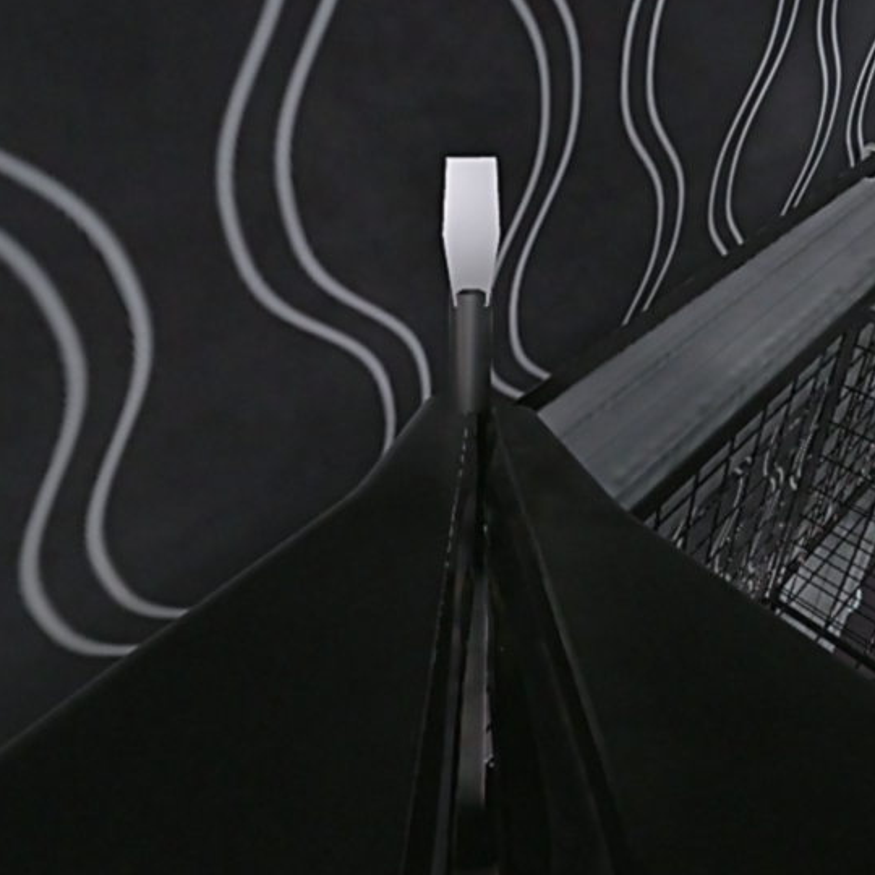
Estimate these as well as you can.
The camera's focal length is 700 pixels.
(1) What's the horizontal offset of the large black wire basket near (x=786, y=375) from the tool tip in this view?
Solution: Laterally, the large black wire basket near (x=786, y=375) lies away from the gripper tips by 6.9 centimeters to the right.
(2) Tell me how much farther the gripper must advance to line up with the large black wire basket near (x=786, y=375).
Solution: The large black wire basket near (x=786, y=375) lies ahead of the gripper tips, along the gripper axis, by 5.2 centimeters.
